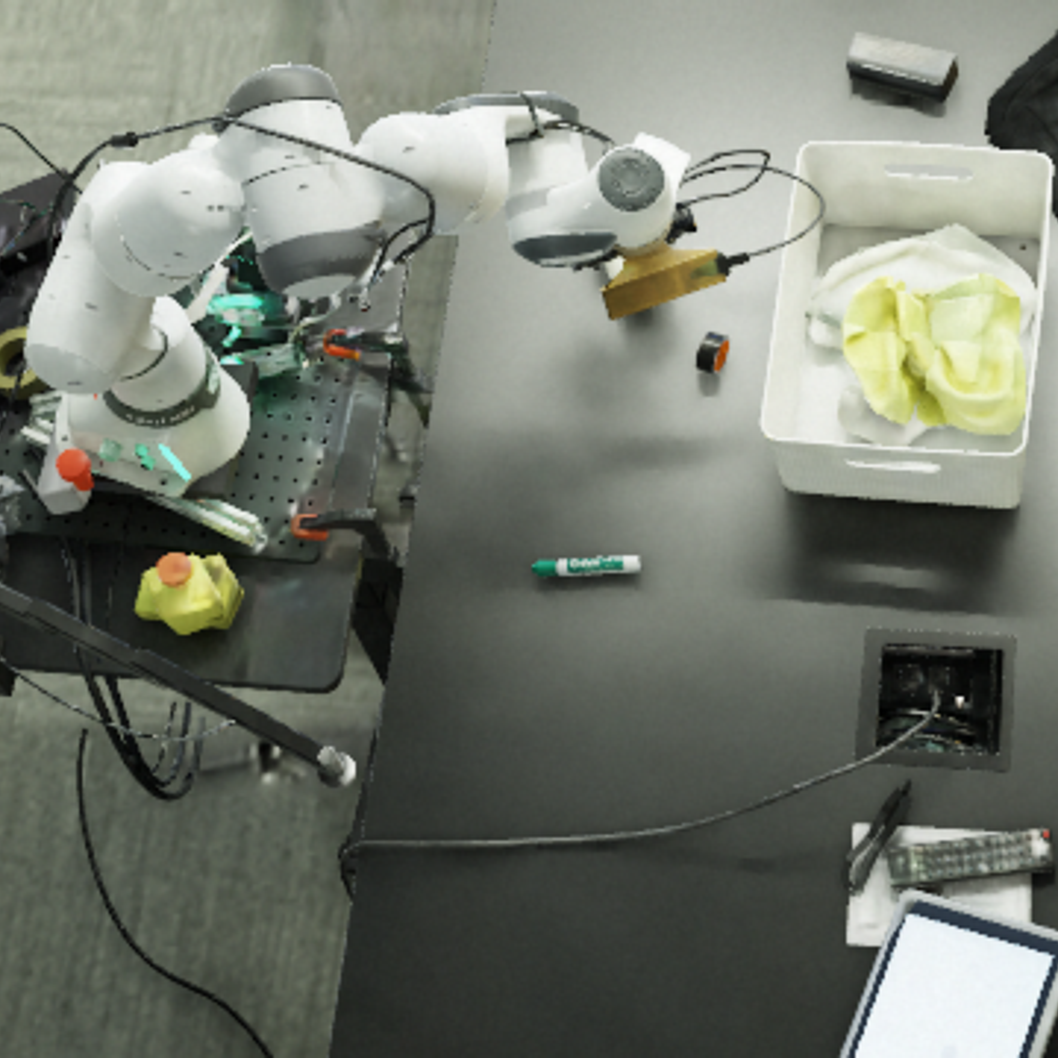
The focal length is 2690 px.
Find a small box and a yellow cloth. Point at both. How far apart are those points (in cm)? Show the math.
Small box: at (909, 74), depth ≈ 320.8 cm
Yellow cloth: at (900, 357), depth ≈ 299.9 cm
Offset across the image ≈ 35.2 cm
Depth offset = 320.8 - 299.9 = 20.9 cm
Distance = sqrt(offset across the image^2 + depth offset^2) = sqrt(35.2^2 + 20.9^2) = 40.9 cm
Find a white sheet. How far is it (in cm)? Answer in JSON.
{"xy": [868, 930], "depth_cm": 282.5}
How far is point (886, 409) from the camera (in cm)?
298.4
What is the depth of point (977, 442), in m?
3.042
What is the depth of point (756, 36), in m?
3.309
